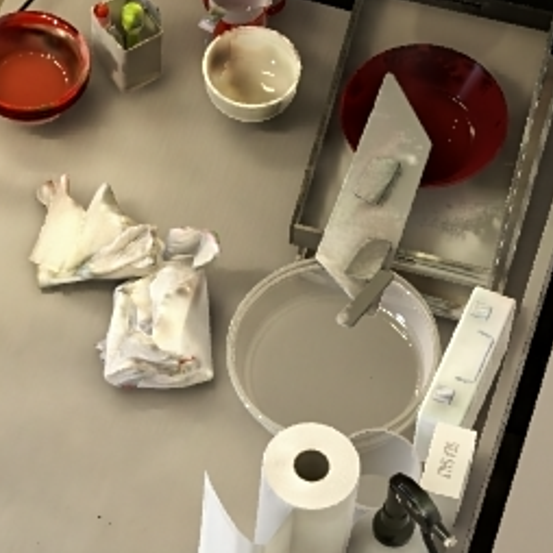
The camera depth at the grey board at column 379, row 192 is 3.80m.
From where the picture was taken, point column 68, row 440 is about 3.74m away.
Point column 257, row 175 appears at a camera distance of 3.94m.
Between point column 464, row 5 and the white bowl at column 260, row 85, the distance is 0.29m.
